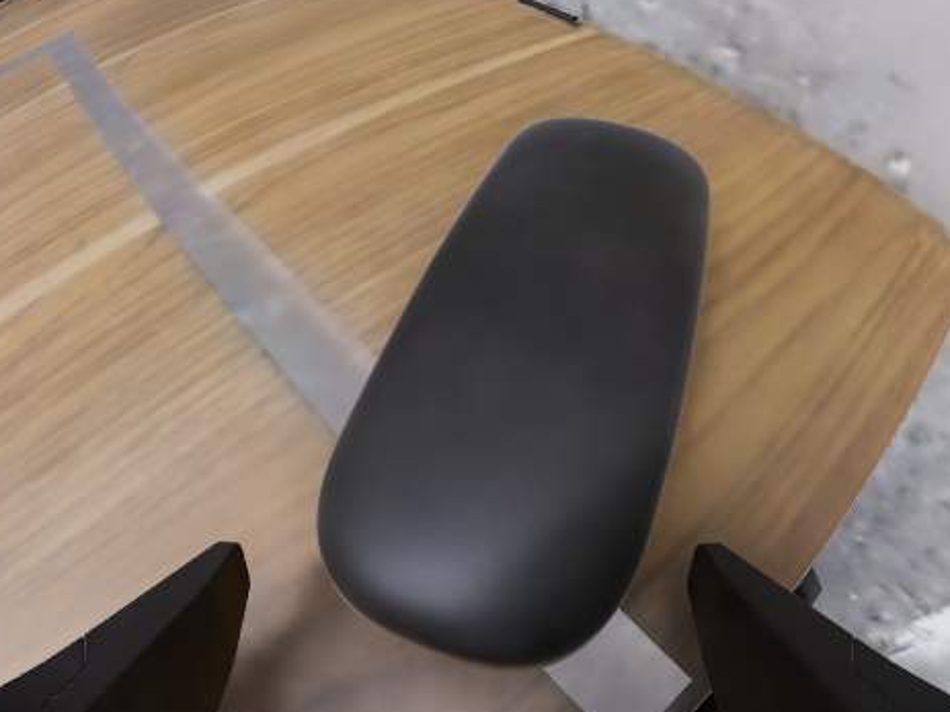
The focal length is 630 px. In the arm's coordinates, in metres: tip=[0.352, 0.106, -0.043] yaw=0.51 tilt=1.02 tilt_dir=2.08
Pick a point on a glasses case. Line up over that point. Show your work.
Glasses case: pixel (546, 485)
Going straight down, the gripper lands at: (468, 602)
Offset right in the picture ≈ 0.013 m
Offset up in the picture ≈ 0.013 m
Picture right, in the arm's axes = (cos(yaw), sin(yaw)) = (cos(0.51), sin(0.51)) = (0.873, 0.488)
Picture up, in the arm's axes = (-sin(yaw), cos(yaw)) = (-0.488, 0.873)
Move = offset right × picture right + offset up × picture up = 0.013 × (0.873, 0.488) + 0.013 × (-0.488, 0.873) = (0.005, 0.018) m
New position = tip + move = (0.352, 0.106) + (0.005, 0.018) = (0.357, 0.124) m
Length of the move = √(0.005² + 0.018²) = 0.019 m
Lined up before the move (within 0.02 m)? 0.019 < 0.02, so yes
